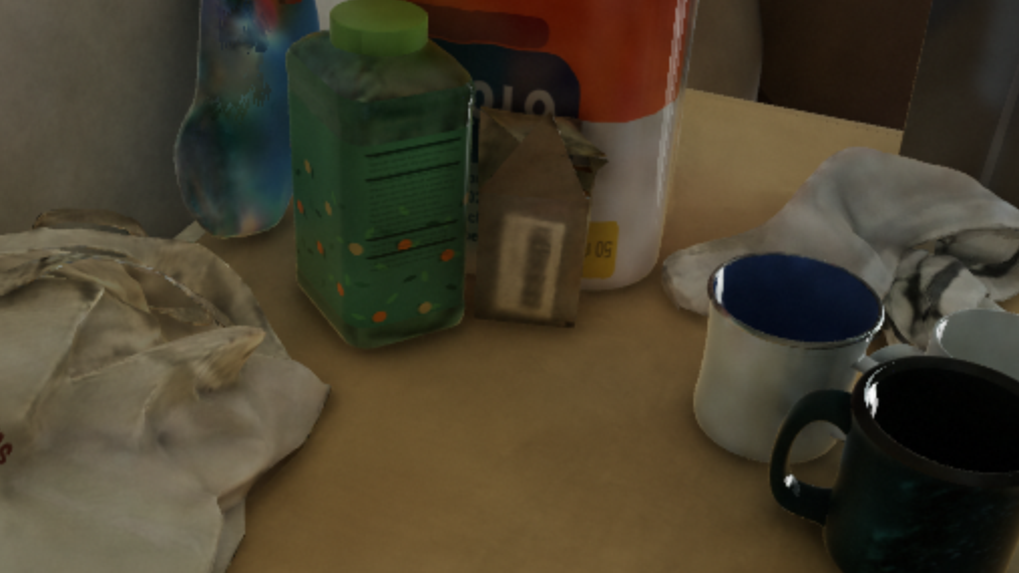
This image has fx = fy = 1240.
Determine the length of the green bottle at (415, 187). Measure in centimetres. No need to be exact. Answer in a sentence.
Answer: The longest side of the green bottle at (415, 187) is approximately 18 centimetres.
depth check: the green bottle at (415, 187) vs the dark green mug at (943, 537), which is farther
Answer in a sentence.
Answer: Between the dark green mug at (943, 537) and the green bottle at (415, 187), the one that lies farther from the camera is the green bottle.
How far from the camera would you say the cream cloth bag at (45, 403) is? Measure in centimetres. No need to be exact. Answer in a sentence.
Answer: In this image, the depth of the cream cloth bag at (45, 403) is roughly 61 centimetres.
